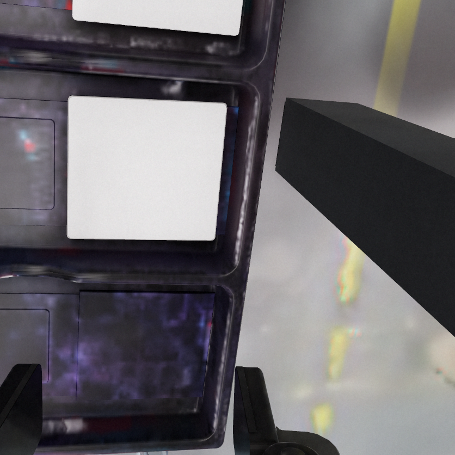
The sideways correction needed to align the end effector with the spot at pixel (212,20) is 2 centimetres to the right.
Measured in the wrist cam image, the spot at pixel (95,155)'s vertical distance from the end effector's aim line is 7 centimetres up.
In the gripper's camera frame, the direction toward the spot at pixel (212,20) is up.
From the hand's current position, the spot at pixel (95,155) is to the left.
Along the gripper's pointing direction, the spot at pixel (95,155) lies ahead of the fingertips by 2 centimetres.
